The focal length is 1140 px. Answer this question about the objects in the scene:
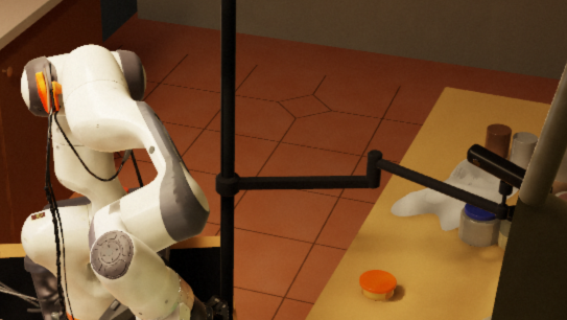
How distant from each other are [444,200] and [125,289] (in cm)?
128.0

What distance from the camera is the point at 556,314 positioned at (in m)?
0.856

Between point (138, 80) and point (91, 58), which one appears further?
point (138, 80)

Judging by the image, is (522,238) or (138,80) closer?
(522,238)

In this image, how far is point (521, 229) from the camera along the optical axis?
88.2 centimetres

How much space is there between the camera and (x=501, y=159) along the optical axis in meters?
2.167

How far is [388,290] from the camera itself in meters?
2.349

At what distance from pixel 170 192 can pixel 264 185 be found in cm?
77.6

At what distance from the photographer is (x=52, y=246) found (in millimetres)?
2090

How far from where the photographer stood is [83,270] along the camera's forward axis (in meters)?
2.142

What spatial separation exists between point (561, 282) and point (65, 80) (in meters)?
1.146

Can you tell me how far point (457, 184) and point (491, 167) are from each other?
598 mm

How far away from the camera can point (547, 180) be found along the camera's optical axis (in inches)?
34.78

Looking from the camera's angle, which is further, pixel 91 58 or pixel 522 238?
pixel 91 58

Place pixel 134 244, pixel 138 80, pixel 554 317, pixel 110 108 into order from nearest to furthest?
pixel 554 317, pixel 134 244, pixel 110 108, pixel 138 80

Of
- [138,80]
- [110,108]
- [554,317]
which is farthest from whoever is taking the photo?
[138,80]

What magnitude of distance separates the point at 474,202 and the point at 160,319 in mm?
821

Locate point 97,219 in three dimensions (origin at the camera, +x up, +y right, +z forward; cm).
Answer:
(-8.7, -27.5, 166.6)

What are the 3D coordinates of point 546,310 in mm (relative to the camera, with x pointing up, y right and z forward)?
(-111, 194, 855)

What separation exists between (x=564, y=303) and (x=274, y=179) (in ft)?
5.112

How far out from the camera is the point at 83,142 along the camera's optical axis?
1807 millimetres

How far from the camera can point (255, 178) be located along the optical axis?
2.402 m

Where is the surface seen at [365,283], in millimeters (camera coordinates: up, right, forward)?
(-256, 170, 2363)
